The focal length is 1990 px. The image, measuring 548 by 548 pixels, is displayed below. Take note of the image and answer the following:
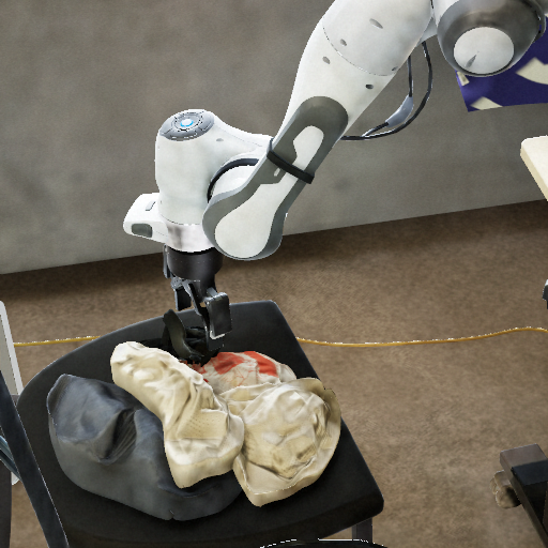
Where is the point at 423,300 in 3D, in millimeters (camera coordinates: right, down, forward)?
(277, 49, 3694)

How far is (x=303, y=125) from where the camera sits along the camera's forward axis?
2.349 m

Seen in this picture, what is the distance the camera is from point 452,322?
3645 millimetres

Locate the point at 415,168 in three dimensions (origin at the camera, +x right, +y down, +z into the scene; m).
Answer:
(0.256, -0.190, 3.583)

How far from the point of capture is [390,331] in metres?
3.628

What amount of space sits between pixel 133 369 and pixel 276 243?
335mm

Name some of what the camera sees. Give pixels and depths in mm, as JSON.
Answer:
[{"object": "beige cloth", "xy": [202, 425], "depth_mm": 2605}, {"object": "dark crumpled cloth", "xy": [177, 332], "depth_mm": 2696}]

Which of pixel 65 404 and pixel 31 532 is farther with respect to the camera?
pixel 31 532

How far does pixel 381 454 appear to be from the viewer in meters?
3.387

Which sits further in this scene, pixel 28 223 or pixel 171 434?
pixel 28 223

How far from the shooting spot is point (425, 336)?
3.616 meters

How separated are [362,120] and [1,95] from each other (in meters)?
0.638

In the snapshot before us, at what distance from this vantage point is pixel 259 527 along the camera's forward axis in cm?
262.6

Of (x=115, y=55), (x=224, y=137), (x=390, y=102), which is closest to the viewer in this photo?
(x=224, y=137)

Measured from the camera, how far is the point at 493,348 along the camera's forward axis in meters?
3.591

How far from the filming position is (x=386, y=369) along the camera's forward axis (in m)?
3.549

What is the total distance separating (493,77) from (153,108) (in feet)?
1.881

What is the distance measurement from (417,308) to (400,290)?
0.059m
